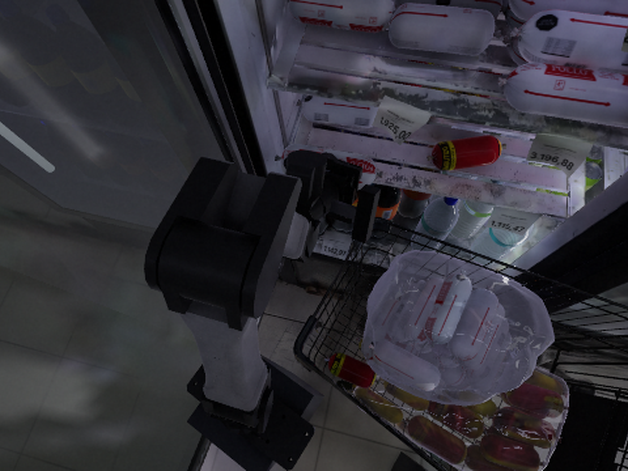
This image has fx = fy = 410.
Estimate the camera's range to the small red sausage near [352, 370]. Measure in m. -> 1.071 m
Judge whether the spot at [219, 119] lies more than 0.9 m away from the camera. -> no
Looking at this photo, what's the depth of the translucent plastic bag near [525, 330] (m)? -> 0.860 m
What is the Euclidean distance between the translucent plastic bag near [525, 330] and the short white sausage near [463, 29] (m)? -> 0.596 m
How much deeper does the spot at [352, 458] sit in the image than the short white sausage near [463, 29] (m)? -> 0.779 m
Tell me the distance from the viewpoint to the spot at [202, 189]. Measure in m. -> 0.336 m
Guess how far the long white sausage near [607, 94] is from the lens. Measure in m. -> 0.595 m
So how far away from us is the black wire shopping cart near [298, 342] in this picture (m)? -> 0.846 m
